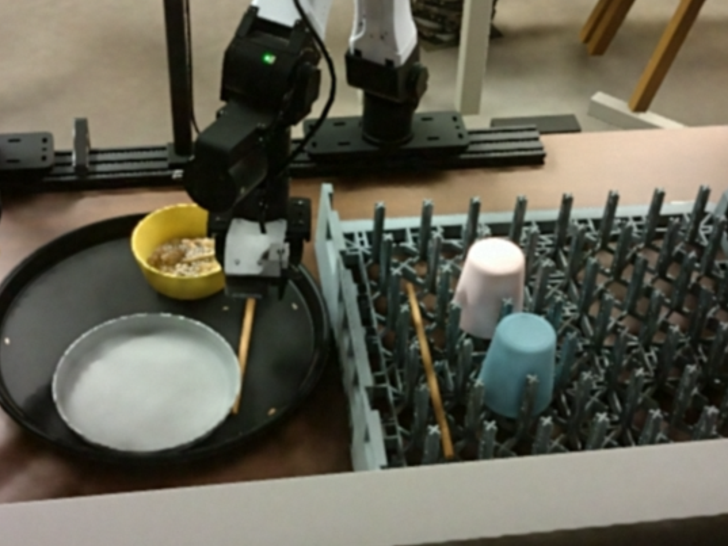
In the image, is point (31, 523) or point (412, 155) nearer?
point (31, 523)

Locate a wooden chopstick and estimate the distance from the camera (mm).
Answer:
(433, 389), 1254 mm

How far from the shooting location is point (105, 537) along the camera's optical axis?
0.695 m

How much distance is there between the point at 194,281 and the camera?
133.5 centimetres

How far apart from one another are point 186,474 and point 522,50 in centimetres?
214.0

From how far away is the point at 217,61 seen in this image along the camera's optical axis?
9.916 ft

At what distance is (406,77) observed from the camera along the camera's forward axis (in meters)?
1.444

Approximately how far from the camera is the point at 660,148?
1.629 m

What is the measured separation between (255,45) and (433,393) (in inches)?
15.06

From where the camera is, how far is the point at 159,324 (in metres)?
1.325

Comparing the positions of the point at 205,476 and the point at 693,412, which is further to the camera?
the point at 693,412

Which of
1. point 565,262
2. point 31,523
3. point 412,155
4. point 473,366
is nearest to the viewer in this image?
point 31,523

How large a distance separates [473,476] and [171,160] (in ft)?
2.832

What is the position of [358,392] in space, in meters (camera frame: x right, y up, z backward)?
(-0.005, -0.115, -1.211)

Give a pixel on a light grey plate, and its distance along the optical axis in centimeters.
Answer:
(195, 375), 128.8 centimeters

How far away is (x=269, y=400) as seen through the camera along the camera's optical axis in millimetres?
1273

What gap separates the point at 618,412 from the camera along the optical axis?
127.2 cm

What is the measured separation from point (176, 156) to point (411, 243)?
12.17 inches

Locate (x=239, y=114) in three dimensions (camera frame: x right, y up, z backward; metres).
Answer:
(-0.113, 0.144, -1.145)

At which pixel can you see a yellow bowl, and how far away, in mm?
[191, 216], 1419 mm
